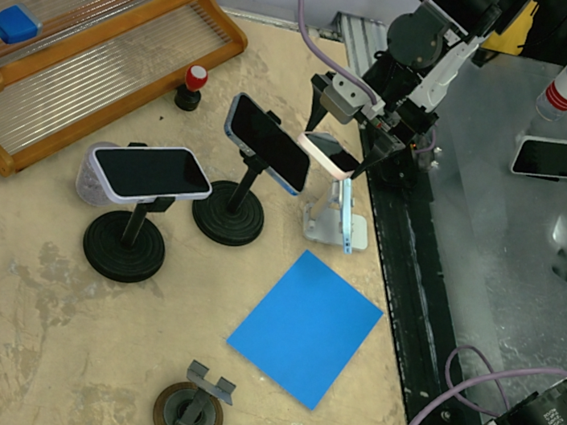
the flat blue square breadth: 0.16 m
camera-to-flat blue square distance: 1.36 m
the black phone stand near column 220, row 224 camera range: 1.32 m
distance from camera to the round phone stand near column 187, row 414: 1.15 m
